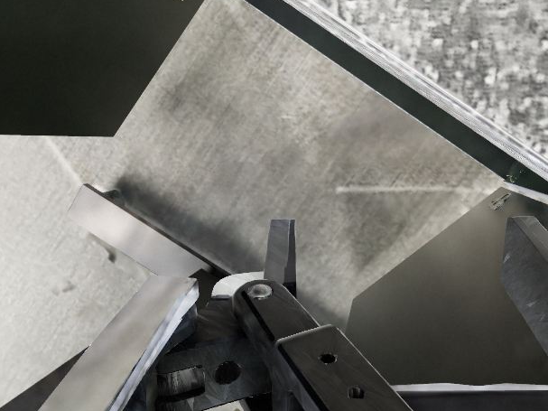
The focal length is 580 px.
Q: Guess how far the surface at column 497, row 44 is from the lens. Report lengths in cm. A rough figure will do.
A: I'd say 20 centimeters.
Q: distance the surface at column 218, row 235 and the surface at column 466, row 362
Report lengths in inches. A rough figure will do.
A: It comes to 29 inches.
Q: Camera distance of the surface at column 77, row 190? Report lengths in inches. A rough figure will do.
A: It's 46 inches away.
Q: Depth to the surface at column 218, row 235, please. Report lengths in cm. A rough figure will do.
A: Looks like 113 centimeters.
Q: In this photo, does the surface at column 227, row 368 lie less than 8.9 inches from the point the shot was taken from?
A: yes
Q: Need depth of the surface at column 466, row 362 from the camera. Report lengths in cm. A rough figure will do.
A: Somewhere near 44 centimeters.
